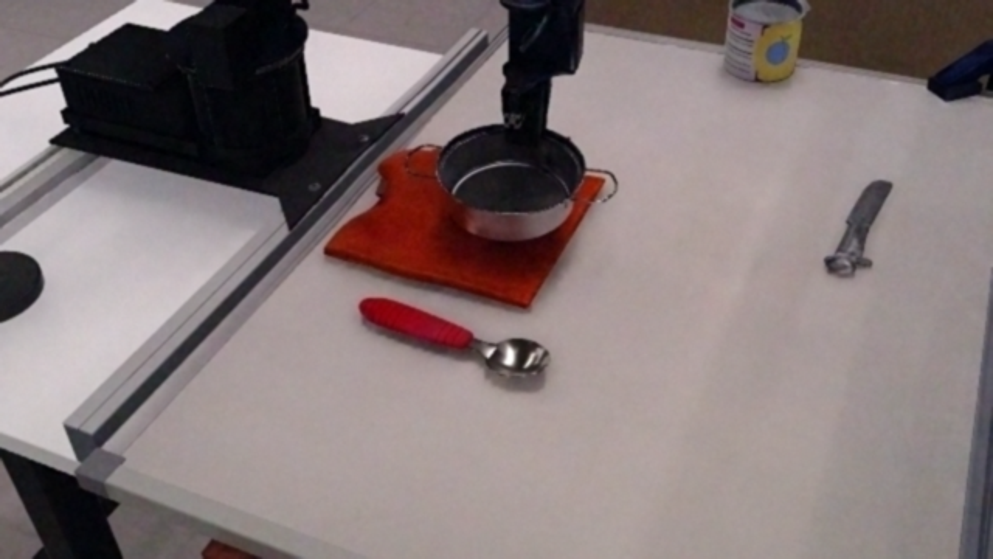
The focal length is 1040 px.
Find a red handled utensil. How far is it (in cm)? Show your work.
Position in the image: (444, 333)
Opposite edges: (360, 312), (546, 366)
Span in the image = sqrt((546 - 360)^2 + (366 - 312)^2) = 194 px
Physical span ≈ 12.7 cm
Distance = focal length * physical span / span in the image = 1040 * 12.7 / 194 = 68.1 cm
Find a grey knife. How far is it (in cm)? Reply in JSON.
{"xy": [851, 244], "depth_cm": 71.6}
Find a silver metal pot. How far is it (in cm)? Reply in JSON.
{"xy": [518, 201], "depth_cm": 71.8}
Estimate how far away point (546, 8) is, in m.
0.651
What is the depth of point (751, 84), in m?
0.901
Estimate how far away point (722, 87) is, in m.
0.898
